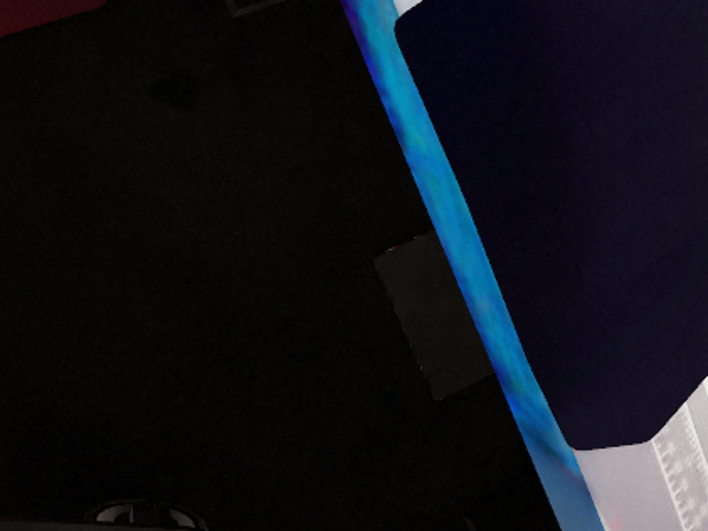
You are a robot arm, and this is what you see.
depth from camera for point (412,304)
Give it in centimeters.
100.1cm
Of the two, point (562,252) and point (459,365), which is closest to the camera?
point (562,252)
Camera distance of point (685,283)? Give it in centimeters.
26.8cm
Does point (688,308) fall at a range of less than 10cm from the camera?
no
